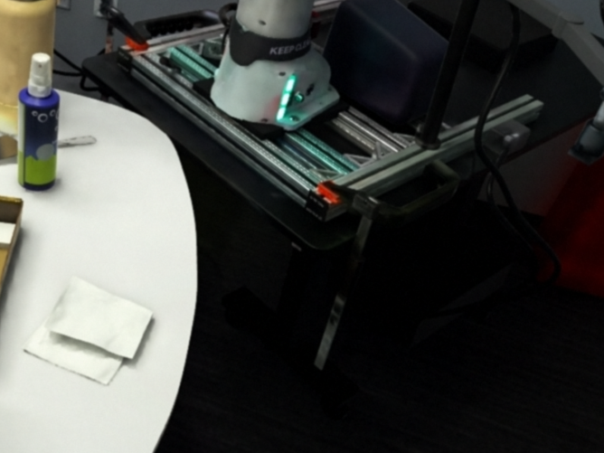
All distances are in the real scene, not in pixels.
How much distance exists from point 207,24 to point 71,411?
923 mm

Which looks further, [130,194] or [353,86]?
[353,86]

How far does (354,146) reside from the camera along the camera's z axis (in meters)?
1.368

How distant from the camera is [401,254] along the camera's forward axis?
214.4 centimetres

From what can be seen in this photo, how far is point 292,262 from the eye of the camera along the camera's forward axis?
179.4 centimetres

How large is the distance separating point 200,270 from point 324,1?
832 mm

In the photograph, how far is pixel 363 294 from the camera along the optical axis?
2.052 m

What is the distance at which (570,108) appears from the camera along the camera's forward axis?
1651 mm

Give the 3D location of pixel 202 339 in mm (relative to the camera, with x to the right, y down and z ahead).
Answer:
(-246, 277, 2028)

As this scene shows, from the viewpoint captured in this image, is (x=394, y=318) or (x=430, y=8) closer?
(x=430, y=8)

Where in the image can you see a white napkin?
[85, 346]

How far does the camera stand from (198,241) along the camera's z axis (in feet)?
7.594

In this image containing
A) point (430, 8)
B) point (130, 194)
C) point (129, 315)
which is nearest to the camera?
point (129, 315)

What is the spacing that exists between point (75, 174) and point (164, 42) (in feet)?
1.306

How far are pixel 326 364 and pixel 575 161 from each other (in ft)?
3.604

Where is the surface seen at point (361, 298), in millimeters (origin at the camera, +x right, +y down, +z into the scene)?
(145, 178, 2062)

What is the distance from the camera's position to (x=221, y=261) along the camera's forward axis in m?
2.271

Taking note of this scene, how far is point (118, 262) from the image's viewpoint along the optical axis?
103.2 cm
